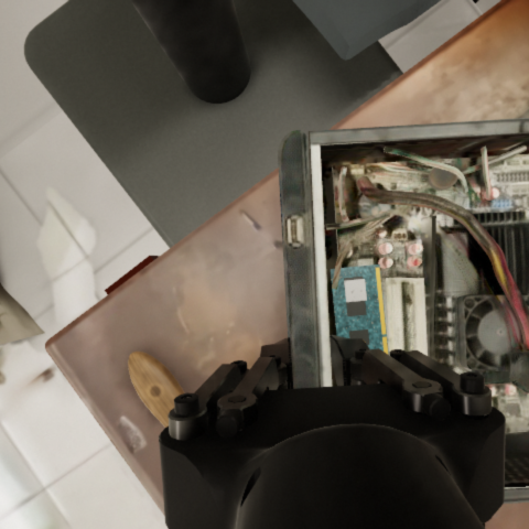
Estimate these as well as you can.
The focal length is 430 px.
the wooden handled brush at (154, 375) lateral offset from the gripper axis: left by 93 millimetres
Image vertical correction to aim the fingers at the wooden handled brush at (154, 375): down
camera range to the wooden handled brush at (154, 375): 268 millimetres
